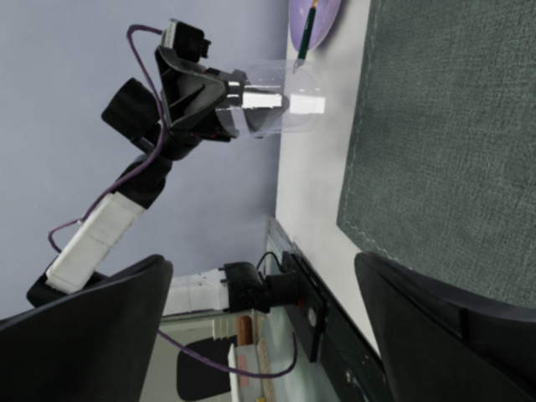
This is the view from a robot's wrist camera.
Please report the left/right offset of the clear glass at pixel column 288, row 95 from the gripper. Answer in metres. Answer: right: 0.024 metres
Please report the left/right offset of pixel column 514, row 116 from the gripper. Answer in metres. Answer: right: 0.177 metres
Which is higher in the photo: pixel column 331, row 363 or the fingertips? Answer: the fingertips
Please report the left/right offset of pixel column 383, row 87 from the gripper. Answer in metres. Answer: right: 0.142 metres
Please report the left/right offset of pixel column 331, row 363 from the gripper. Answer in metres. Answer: right: 0.109 metres
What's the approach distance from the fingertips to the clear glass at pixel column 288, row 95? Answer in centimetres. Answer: about 16.6 centimetres
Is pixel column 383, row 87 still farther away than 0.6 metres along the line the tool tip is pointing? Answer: no
